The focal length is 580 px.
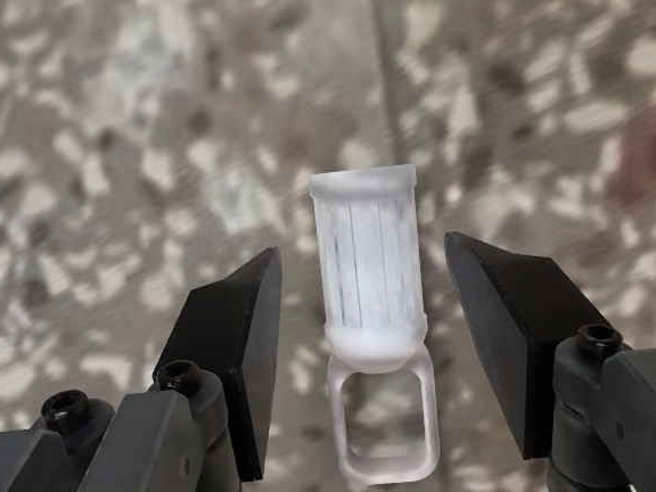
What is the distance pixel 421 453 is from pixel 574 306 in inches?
3.53

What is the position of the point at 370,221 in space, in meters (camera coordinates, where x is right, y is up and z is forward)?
(0.010, 0.006, 0.138)

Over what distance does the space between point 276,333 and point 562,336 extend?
0.06 m

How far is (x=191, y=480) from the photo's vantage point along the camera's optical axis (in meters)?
0.06

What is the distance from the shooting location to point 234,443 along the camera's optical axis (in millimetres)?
85

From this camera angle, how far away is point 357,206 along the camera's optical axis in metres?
0.14

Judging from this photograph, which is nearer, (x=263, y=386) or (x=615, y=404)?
(x=615, y=404)

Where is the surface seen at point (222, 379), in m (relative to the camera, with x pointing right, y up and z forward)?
(-0.015, -0.018, 0.081)

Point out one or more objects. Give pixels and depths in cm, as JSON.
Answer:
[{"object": "white plastic cap", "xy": [366, 289], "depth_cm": 14.1}]

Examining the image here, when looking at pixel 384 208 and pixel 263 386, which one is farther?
pixel 384 208

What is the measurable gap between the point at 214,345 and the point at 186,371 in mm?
11

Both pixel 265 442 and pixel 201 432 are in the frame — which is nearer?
pixel 201 432

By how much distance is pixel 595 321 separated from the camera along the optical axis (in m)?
0.08

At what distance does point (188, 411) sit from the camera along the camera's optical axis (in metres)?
0.07

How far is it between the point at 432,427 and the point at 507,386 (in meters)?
0.07

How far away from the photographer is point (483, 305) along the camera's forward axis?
0.339 feet

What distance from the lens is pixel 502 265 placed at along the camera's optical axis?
101 mm

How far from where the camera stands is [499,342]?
3.71 inches
